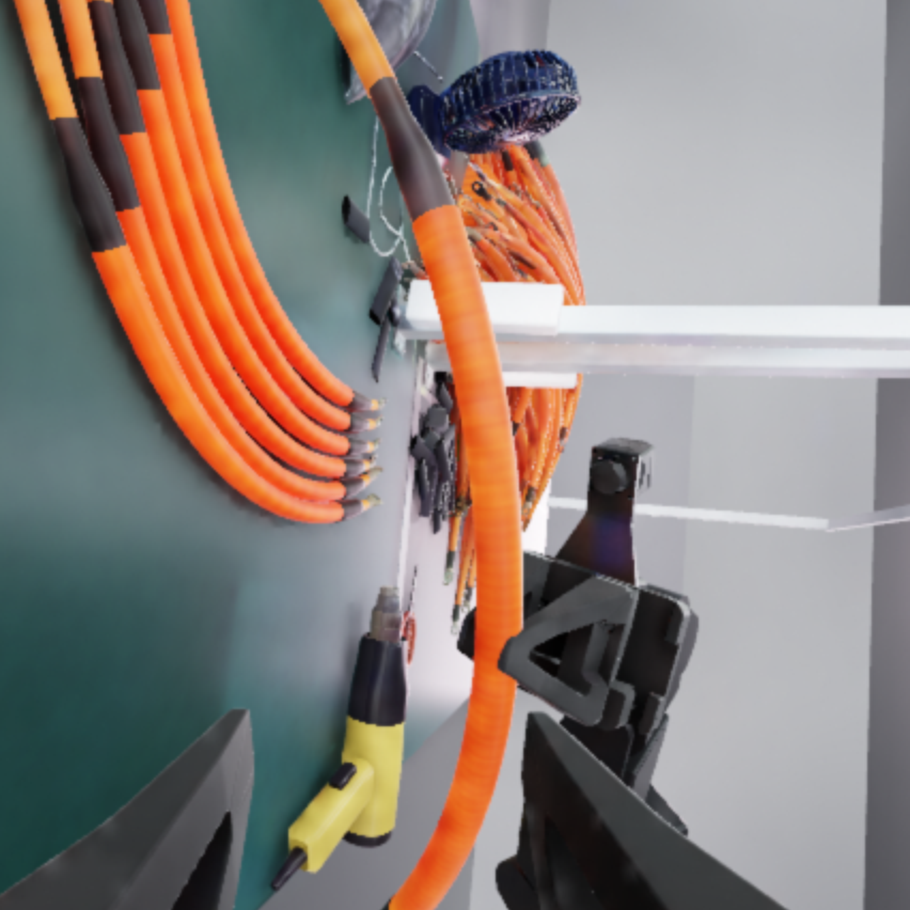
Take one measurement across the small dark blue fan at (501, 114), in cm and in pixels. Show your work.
Physical size ≈ 10.3 cm
Endpoints: (482, 62), (513, 145)
Apparent size = √((513 - 482)² + (145 - 62)²) = 89 px
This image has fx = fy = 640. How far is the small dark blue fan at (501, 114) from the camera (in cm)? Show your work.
Distance = focal length × physical size / apparent size = 640 × 10.3 / 89 = 74.1 cm
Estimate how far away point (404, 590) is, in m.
0.901
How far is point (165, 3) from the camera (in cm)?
34.1
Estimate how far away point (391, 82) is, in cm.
24.5
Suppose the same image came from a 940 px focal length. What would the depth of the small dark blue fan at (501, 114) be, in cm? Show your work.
Distance = focal length × physical size / apparent size = 940 × 10.3 / 89 = 108.8 cm
